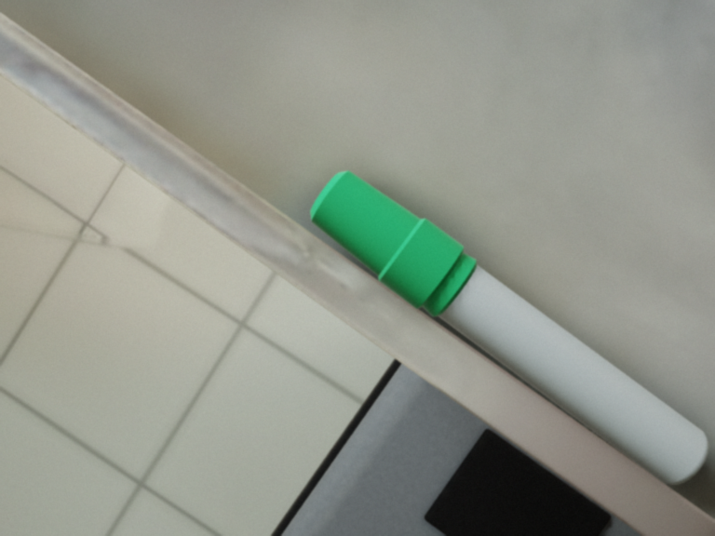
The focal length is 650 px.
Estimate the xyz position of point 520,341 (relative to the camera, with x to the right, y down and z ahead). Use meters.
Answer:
(0.043, 0.019, 0.171)

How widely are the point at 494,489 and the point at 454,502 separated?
0.056 meters

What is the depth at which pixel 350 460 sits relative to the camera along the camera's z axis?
0.887 metres

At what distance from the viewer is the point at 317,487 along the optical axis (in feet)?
3.000

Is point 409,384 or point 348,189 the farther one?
point 409,384

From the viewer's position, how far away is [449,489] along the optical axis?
86.3 centimetres

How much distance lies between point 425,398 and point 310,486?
24.6 cm

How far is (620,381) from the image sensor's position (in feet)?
0.563

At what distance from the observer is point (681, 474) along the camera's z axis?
17.0 cm

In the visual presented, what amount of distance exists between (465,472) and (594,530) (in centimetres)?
18.5

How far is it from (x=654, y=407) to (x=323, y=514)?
2.560 ft

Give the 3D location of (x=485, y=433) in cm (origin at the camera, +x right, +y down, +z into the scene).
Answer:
(17.1, 22.1, 86.3)

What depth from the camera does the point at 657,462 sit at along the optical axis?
0.560ft

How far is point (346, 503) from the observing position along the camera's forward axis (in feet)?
2.877

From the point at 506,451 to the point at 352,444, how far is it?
0.210 m

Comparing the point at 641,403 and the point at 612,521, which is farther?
the point at 612,521

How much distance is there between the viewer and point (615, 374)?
0.173 metres

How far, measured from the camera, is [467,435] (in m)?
0.870

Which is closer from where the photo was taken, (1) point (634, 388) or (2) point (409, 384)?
(1) point (634, 388)

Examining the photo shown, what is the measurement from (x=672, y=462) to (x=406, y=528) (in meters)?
0.764

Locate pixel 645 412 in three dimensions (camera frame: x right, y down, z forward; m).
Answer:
(0.076, 0.038, 0.170)
